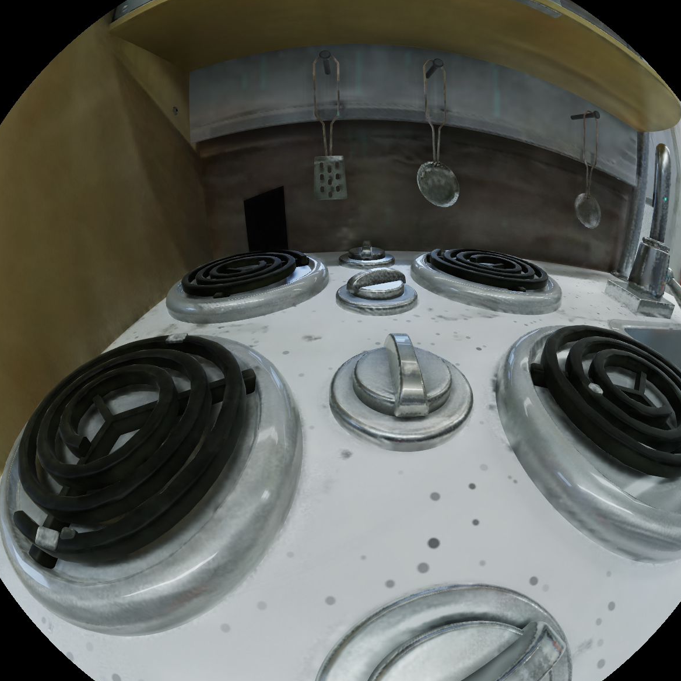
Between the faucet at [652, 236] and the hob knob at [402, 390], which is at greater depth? faucet
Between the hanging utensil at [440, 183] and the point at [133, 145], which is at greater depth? hanging utensil at [440, 183]
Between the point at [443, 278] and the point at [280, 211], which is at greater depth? point at [280, 211]
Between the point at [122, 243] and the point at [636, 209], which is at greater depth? point at [636, 209]
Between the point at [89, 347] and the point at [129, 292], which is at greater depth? point at [129, 292]
